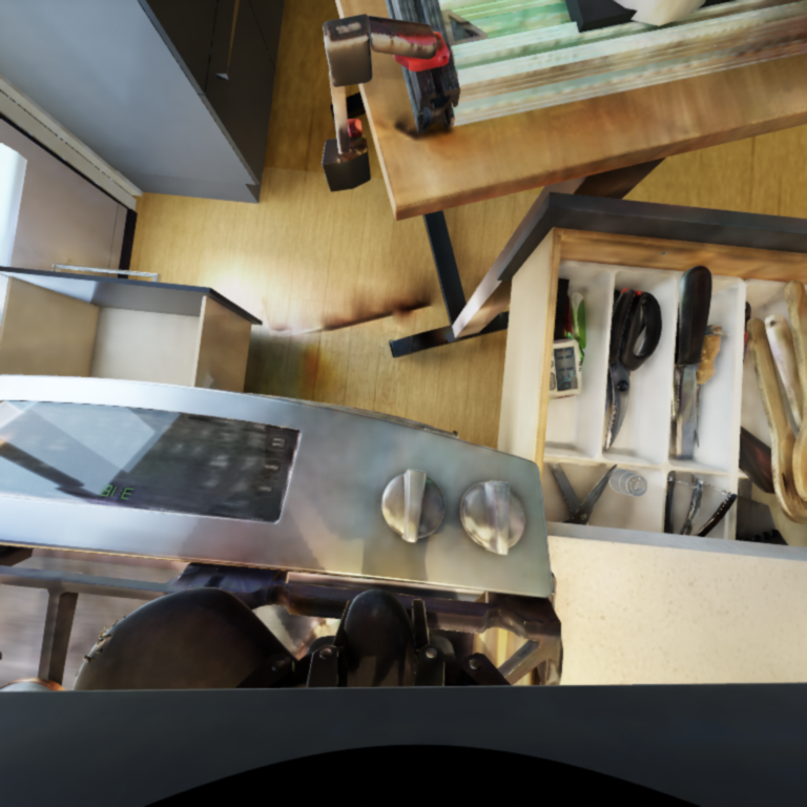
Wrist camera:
[request] How big is the sideways gap from the hand to the range knob at pixel x=400, y=508, and which way? In m, please.
[reply] right 0.009 m
[request] Before grasping the utensil drawer at pixel x=577, y=216, should you move the gripper right?
[reply] yep
[request] Quick check: fingertips to the utensil drawer at pixel x=577, y=216, along the approach axis, how far? In m, please.
[reply] 0.094 m
[request] How far forward until the jaws are level with the range knob at pixel x=400, y=508? In m, please.
[reply] 0.042 m
